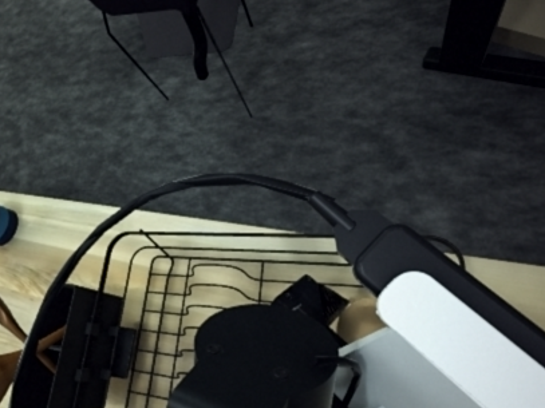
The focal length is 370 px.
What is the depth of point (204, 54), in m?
1.28
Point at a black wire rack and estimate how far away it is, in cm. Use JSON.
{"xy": [78, 397], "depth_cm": 44.3}
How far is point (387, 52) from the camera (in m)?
1.46
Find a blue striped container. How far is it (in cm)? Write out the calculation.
Location: (12, 216)
Endpoints: (0, 246), (14, 211)
Apparent size = sqrt((14 - 0)**2 + (246 - 211)**2) = 38 px
Actual size ~ 6.8 cm
Distance from the camera = focal length * actual size / apparent size = 370 * 6.8 / 38 = 66.2 cm
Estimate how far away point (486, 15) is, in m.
1.08
